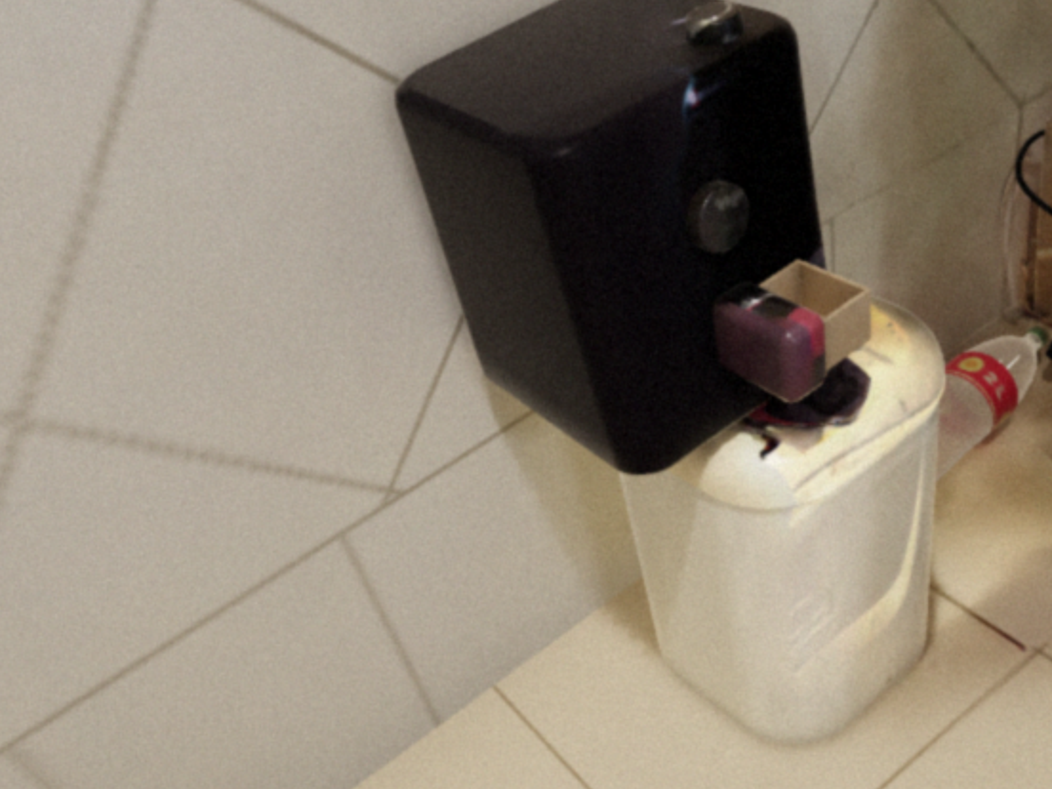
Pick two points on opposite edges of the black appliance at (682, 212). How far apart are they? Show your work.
Actual span ≈ 29.8 cm
Opposite edges: (452, 278), (813, 175)
Span in pixels = √((813 - 452)² + (278 - 175)²) = 375 px
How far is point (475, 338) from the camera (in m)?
0.930
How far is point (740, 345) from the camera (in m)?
0.778
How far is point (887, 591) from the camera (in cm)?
104.2
